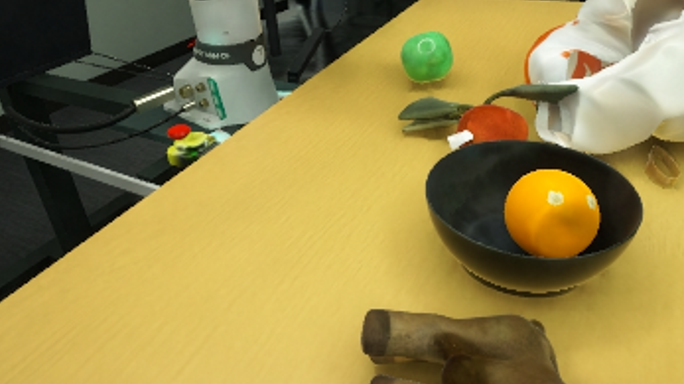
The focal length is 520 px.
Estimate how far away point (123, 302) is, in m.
0.442
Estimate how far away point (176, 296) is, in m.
0.444
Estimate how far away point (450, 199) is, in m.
0.495
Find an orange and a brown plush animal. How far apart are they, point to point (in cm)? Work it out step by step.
Orange: pixel (568, 221), depth ≈ 41.8 cm
Brown plush animal: pixel (493, 365), depth ≈ 31.3 cm
Gap in the image plane ≈ 11.3 cm
Depth gap = 41.8 - 31.3 = 10.5 cm
Total distance = √(gap in the image plane² + depth gap²) = √(11.3² + 10.5²) = 15.4 cm
